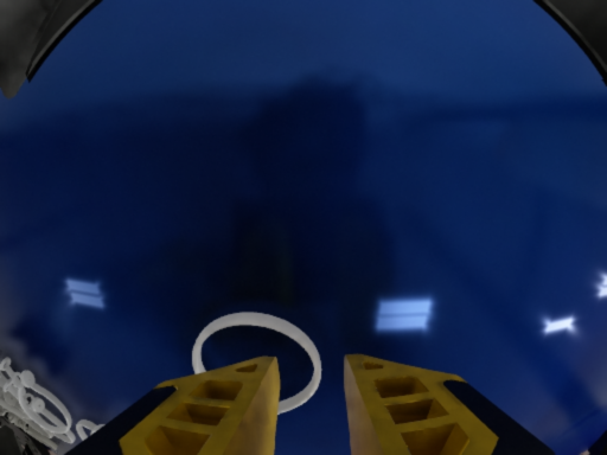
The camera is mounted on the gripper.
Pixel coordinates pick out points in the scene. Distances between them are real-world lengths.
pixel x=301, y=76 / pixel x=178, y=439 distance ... 8.8 cm.
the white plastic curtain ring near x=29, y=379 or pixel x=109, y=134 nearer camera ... Pixel x=109, y=134.
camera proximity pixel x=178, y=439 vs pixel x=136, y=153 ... Pixel x=178, y=439.
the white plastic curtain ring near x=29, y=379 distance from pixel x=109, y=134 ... 17.8 cm.
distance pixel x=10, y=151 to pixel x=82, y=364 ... 10.6 cm.
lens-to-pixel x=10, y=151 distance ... 7.6 cm.
